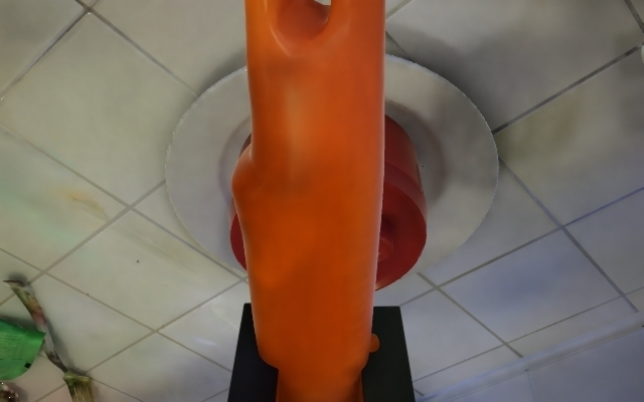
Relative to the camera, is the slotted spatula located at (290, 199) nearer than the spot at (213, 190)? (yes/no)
yes
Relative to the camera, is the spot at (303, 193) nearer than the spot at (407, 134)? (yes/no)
yes
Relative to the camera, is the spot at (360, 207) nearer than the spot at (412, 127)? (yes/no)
yes
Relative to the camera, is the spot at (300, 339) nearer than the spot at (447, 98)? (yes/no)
yes
